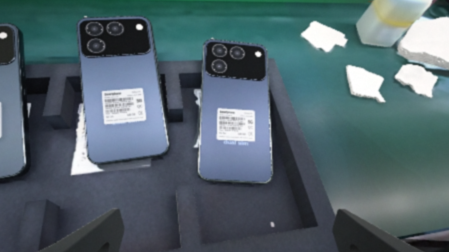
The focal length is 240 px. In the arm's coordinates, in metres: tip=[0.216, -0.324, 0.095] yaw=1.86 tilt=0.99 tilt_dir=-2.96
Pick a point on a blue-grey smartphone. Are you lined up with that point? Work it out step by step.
Blue-grey smartphone: at (116, 113)
Where the gripper would land, going straight down: (205, 243)
Error right in the picture ~ -0.094 m
Error up in the picture ~ 0.116 m
Picture right, in the arm's axes = (cos(yaw), sin(yaw)) = (cos(1.86), sin(1.86)) = (-0.285, 0.958)
Picture up, in the arm's axes = (-sin(yaw), cos(yaw)) = (-0.958, -0.285)
Move = error right * picture right + error up * picture up = -0.094 * (-0.285, 0.958) + 0.116 * (-0.958, -0.285) = (-0.084, -0.123) m
Goal = tip + move = (0.216, -0.324) + (-0.084, -0.123) = (0.132, -0.447) m
Length of the move = sqrt((-0.084)**2 + (-0.123)**2) = 0.149 m
Lined up (within 0.02 m)? 0.149 >= 0.02, so no
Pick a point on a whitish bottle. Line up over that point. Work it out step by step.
Whitish bottle: at (387, 20)
Where the gripper would land, going straight down: (205, 243)
Error right in the picture ~ 0.254 m
Error up in the picture ~ 0.304 m
Picture right, in the arm's axes = (cos(yaw), sin(yaw)) = (cos(1.86), sin(1.86)) = (-0.285, 0.958)
Picture up, in the arm's axes = (-sin(yaw), cos(yaw)) = (-0.958, -0.285)
Move = error right * picture right + error up * picture up = 0.254 * (-0.285, 0.958) + 0.304 * (-0.958, -0.285) = (-0.364, 0.157) m
Goal = tip + move = (0.216, -0.324) + (-0.364, 0.157) = (-0.148, -0.167) m
Length of the move = sqrt((-0.364)**2 + 0.157**2) = 0.396 m
Lined up before moving (within 0.02 m)? 0.396 >= 0.02, so no
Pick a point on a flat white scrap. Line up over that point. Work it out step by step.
Flat white scrap: at (315, 31)
Where the gripper would land, going straight down: (205, 243)
Error right in the picture ~ 0.168 m
Error up in the picture ~ 0.319 m
Picture right, in the arm's axes = (cos(yaw), sin(yaw)) = (cos(1.86), sin(1.86)) = (-0.285, 0.958)
Picture up, in the arm's axes = (-sin(yaw), cos(yaw)) = (-0.958, -0.285)
Move = error right * picture right + error up * picture up = 0.168 * (-0.285, 0.958) + 0.319 * (-0.958, -0.285) = (-0.353, 0.070) m
Goal = tip + move = (0.216, -0.324) + (-0.353, 0.070) = (-0.137, -0.254) m
Length of the move = sqrt((-0.353)**2 + 0.070**2) = 0.360 m
Lined up before moving (within 0.02 m)? 0.360 >= 0.02, so no
